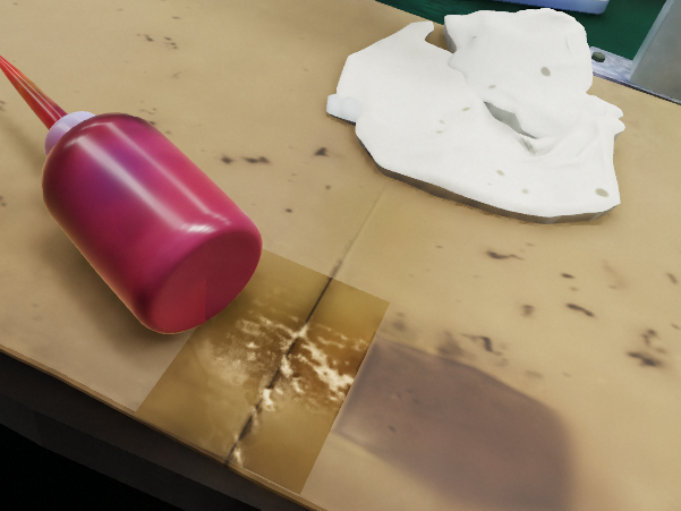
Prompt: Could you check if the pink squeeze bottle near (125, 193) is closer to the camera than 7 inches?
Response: No.

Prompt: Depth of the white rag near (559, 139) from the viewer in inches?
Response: 17.4 inches.

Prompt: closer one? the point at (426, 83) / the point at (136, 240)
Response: The point at (136, 240).

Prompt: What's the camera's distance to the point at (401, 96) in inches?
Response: 18.0 inches.

